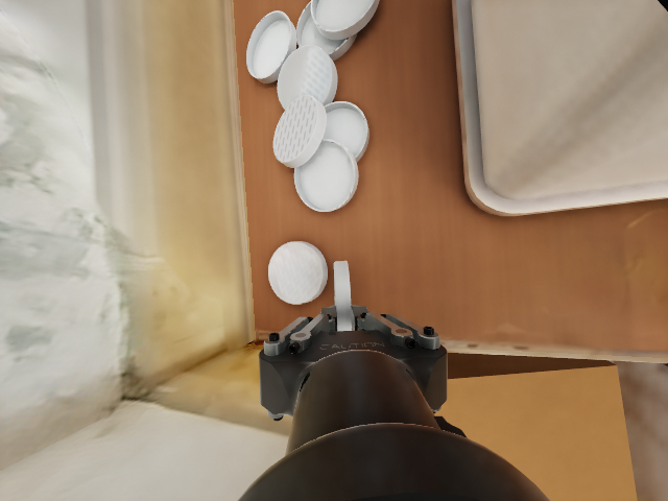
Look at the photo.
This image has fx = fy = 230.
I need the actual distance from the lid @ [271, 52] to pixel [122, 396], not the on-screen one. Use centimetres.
46.8 cm.

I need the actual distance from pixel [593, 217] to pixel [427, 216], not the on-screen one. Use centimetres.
15.0 cm.

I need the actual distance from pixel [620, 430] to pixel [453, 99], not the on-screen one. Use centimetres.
49.6 cm.

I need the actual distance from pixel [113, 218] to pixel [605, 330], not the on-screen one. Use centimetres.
49.9 cm.

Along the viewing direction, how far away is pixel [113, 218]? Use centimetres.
23.9 cm.

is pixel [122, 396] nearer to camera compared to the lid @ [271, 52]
Yes.

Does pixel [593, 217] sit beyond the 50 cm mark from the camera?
No.

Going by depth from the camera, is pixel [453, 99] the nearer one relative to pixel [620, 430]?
Yes.

